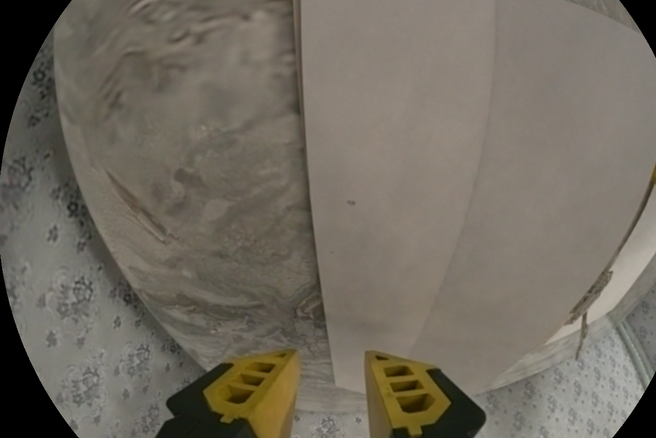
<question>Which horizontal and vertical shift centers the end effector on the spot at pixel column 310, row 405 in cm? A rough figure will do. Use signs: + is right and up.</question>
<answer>[-5, -26]</answer>
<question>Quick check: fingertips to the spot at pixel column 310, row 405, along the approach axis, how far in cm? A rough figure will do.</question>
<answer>14</answer>
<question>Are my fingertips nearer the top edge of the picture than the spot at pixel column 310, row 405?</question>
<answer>Yep.</answer>
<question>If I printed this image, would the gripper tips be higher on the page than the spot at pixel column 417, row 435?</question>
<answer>Yep.</answer>
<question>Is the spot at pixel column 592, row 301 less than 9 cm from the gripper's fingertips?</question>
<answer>Nope.</answer>
